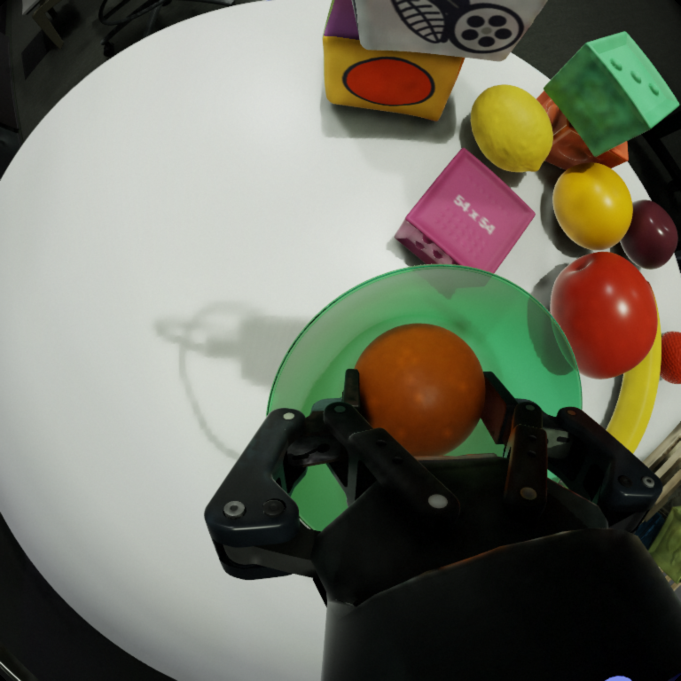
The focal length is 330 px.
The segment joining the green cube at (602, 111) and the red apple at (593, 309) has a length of 11.4 centimetres.
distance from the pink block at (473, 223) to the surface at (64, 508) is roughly 49.5 centimetres
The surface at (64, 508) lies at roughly 26.2 centimetres from the camera.
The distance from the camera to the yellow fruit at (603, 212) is 14.4 centimetres.
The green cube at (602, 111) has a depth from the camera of 10.7 centimetres.
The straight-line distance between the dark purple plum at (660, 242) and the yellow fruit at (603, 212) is 6.6 centimetres.
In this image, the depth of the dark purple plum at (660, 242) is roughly 14.5 centimetres.
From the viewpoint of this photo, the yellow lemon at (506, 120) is 14.3 centimetres away.
